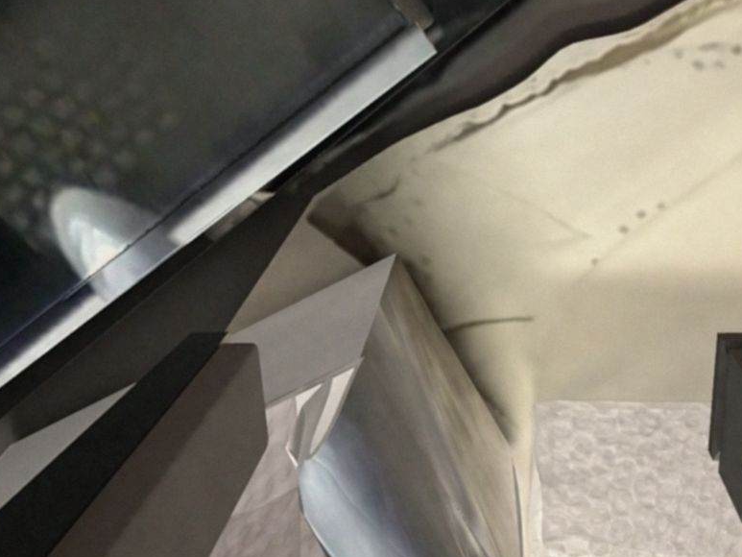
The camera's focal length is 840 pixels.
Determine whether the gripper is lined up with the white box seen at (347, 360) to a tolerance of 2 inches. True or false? false
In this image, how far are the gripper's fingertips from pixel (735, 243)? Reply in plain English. The gap between the jaw tips and pixel (735, 243) is about 10.1 inches.
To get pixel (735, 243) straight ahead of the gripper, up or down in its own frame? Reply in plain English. For pointing at pixel (735, 243), the required vertical shift in the tool frame is down.
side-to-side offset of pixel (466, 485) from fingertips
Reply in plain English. The TCP must translate sideways to align with pixel (466, 485), by 0.3 inches left.
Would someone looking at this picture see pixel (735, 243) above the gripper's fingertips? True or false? True.
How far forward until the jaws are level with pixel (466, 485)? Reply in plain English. Pixel (466, 485) lies ahead of the gripper tips, along the gripper axis, by 6.2 inches.
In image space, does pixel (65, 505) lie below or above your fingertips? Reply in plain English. Pixel (65, 505) appears below the fingertips in the frame.
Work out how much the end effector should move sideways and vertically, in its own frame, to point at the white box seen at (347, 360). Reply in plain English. To center the white box seen at (347, 360) on the tool axis, the gripper moves 1.6 inches left and 2.3 inches down.
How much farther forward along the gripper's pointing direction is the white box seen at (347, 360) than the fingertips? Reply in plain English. To be level with the white box seen at (347, 360), the gripper must still advance 5.6 inches.
